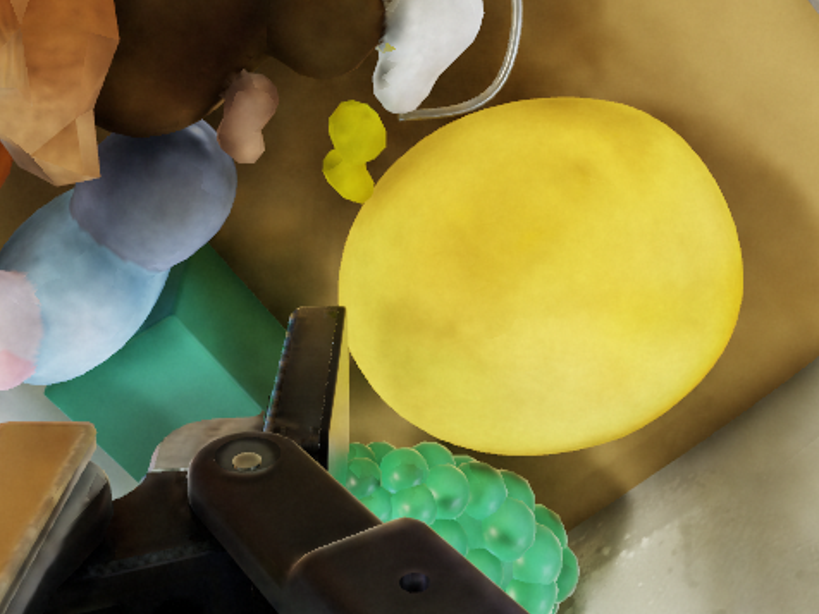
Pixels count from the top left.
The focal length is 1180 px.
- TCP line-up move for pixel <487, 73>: left 0.014 m; up 0.027 m
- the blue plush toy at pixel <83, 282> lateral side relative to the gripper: left
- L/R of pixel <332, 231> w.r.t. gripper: left
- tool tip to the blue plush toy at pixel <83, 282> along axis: 0.009 m
